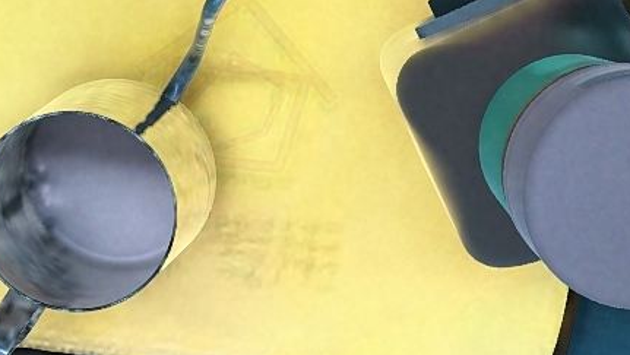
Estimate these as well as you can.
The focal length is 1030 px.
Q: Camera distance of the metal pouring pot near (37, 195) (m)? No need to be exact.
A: About 0.39 m.
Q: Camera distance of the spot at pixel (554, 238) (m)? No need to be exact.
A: About 0.16 m.
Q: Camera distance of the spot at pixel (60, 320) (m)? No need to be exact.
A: About 0.40 m.
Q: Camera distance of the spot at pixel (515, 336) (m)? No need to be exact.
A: About 0.40 m.
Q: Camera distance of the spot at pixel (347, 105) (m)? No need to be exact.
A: About 0.39 m.
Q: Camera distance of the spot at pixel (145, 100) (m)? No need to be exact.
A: About 0.36 m.
